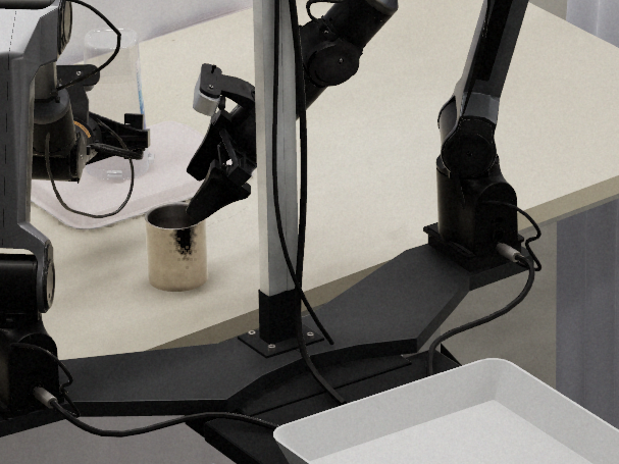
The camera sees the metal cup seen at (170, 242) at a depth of four hundred thirty-two centimetres.
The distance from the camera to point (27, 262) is three hundred ninety-eight centimetres.
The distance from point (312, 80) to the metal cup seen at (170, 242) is twenty-five centimetres.
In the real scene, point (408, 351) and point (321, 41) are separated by thirty-six centimetres, point to point.
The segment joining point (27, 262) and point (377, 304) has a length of forty-five centimetres.
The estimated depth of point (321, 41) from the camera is four hundred twenty-two centimetres.
